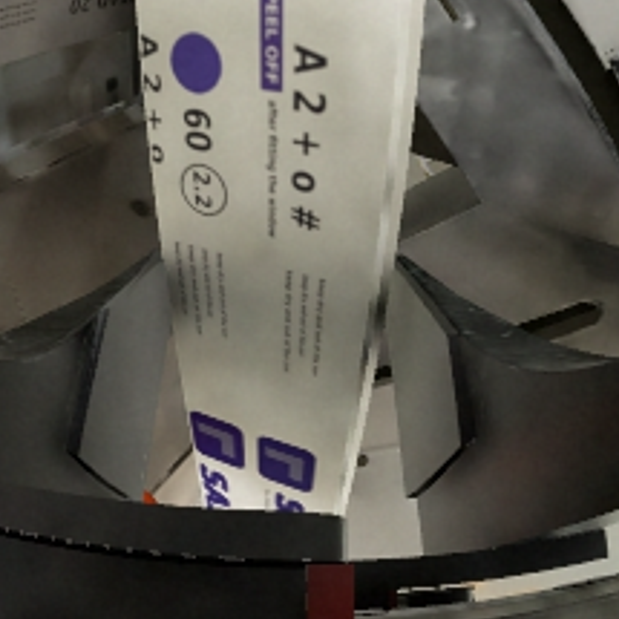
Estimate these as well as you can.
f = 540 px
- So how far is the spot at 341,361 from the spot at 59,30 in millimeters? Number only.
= 257
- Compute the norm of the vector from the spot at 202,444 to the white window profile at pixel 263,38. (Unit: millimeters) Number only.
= 141
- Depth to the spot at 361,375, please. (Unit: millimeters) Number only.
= 138
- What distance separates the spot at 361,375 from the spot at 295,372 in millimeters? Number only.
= 18
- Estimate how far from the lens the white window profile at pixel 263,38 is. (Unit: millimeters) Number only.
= 92
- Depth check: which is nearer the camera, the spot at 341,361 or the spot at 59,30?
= spot at 341,361
